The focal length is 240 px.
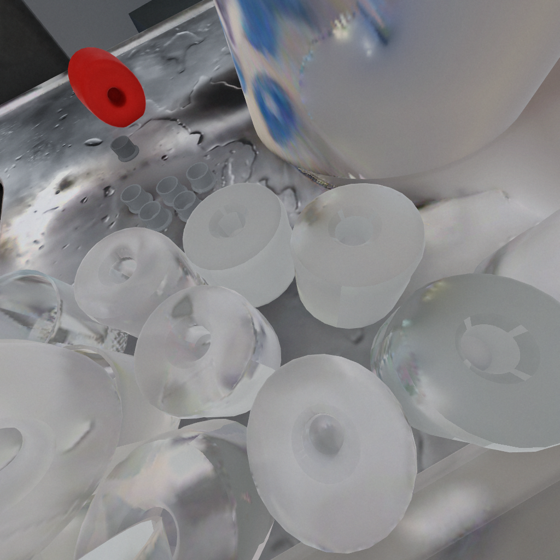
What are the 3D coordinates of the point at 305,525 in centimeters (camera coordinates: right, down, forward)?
(0.7, 7.1, 7.0)

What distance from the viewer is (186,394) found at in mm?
90

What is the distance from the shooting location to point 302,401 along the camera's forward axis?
0.084 metres

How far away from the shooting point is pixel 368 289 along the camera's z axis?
0.093 m

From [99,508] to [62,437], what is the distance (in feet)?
0.110

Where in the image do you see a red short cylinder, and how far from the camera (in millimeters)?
(115,90), 249 millimeters

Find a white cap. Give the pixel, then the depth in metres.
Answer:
(365, 252), 0.095 metres

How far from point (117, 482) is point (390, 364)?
0.105 meters

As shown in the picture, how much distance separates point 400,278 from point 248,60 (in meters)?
0.148

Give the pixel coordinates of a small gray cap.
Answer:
(153, 215)

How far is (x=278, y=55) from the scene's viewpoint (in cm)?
12.1

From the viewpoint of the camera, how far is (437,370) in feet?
0.253

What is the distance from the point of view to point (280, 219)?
11.8 centimetres

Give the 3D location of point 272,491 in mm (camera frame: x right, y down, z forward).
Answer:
(-2, 65, 75)

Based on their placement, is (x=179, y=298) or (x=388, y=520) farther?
(x=179, y=298)

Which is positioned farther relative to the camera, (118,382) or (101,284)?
(101,284)

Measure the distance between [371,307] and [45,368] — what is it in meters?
0.116

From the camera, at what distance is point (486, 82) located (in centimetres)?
11.5

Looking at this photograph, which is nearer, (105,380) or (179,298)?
(105,380)

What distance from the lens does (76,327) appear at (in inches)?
4.95
